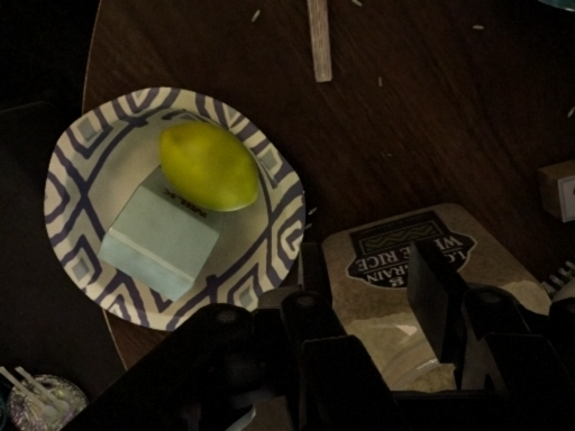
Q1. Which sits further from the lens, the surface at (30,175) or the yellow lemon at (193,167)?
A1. The surface at (30,175)

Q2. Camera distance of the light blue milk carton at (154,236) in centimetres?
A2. Roughly 27.5 cm

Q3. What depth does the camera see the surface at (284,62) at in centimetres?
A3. Roughly 31.5 cm

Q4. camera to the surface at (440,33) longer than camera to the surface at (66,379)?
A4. No

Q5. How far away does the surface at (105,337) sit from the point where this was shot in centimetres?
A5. Roughly 113.8 cm

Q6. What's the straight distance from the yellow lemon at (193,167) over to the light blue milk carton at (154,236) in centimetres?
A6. Roughly 4.1 cm

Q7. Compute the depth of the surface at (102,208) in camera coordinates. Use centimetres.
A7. Roughly 33.7 cm

